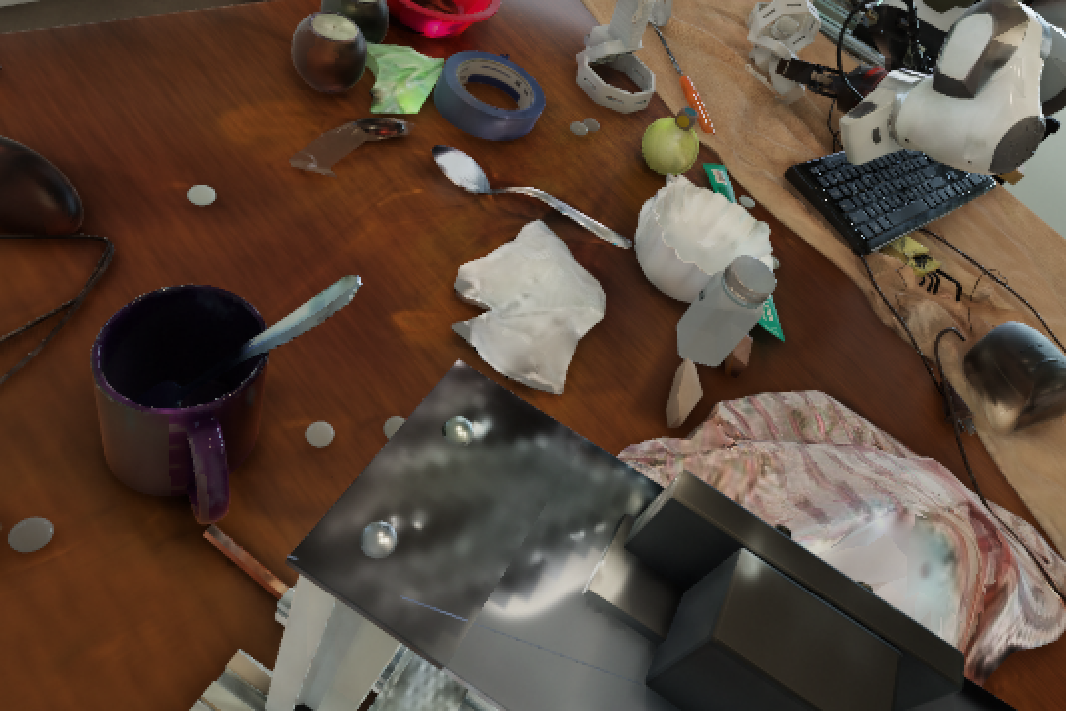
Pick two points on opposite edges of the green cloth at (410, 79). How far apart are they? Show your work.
Physical span ≈ 6.0 cm
Edge pixels: (374, 77), (436, 82)
Span in the image = sqrt((436 - 374)^2 + (82 - 77)^2) = 62 px
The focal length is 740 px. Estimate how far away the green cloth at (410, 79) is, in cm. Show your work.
Distance = focal length * physical span / span in the image = 740 * 6.0 / 62 = 71.6 cm
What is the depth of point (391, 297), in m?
0.590
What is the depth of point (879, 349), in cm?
79.8
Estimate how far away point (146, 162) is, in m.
0.578
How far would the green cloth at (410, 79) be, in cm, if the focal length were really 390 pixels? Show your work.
Distance = focal length * physical span / span in the image = 390 * 6.0 / 62 = 37.7 cm
